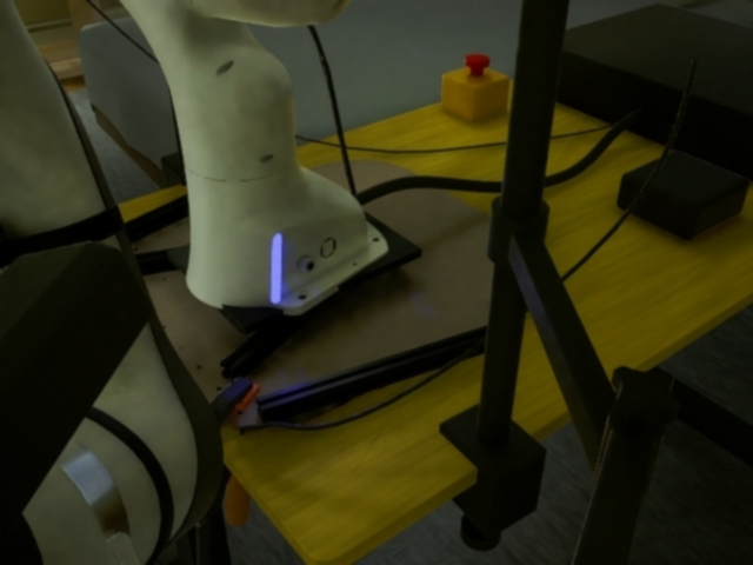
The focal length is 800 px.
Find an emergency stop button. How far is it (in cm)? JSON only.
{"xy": [467, 93], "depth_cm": 126.2}
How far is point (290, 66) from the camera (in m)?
2.17
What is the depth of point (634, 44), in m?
1.32
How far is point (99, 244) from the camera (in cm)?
24.1
